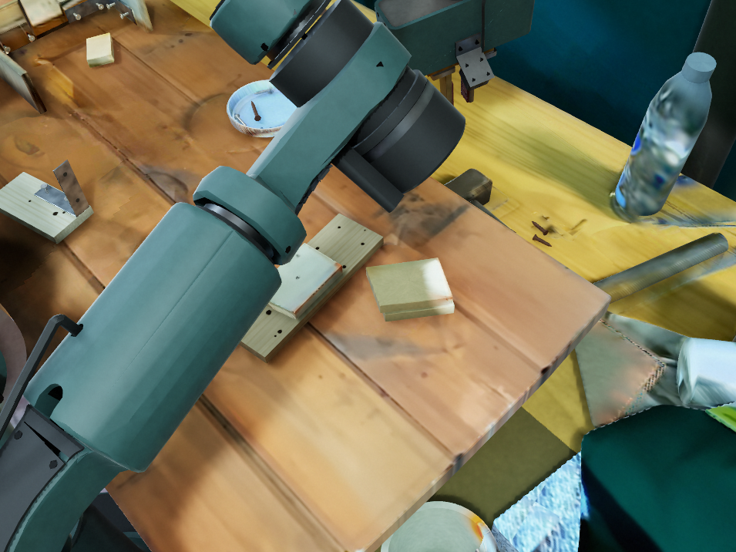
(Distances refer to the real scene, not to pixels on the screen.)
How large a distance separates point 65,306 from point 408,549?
401 mm

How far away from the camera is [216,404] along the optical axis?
62.3 cm

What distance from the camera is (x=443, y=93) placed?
30.93 inches

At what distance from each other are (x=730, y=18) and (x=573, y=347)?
2.362 feet

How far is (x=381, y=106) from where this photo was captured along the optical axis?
36.9 centimetres

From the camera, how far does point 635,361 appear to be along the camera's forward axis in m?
0.714

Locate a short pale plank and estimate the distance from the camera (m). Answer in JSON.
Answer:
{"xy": [19, 196], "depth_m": 0.781}

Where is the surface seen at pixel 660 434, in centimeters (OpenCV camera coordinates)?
(25.2, 13.6, 61.6)

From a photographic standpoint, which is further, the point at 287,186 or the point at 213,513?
the point at 213,513

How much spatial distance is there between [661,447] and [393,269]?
0.924 ft

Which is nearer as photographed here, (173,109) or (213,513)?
(213,513)

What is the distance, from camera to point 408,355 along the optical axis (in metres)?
0.648

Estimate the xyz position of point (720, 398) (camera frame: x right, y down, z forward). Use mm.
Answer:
(316, 110, 642)

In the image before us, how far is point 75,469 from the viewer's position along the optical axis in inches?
11.96

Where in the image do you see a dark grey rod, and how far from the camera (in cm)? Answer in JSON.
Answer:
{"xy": [712, 244], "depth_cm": 86.5}

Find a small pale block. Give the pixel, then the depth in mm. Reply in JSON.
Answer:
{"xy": [95, 48], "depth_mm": 953}

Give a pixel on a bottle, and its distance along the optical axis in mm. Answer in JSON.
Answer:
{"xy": [636, 183], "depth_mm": 889}

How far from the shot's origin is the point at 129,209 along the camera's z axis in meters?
0.778

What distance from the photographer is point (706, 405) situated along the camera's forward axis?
2.156ft

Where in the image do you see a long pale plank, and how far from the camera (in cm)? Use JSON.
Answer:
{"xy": [357, 241], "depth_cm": 72.1}

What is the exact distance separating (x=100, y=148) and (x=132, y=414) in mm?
618

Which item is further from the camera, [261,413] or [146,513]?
[261,413]
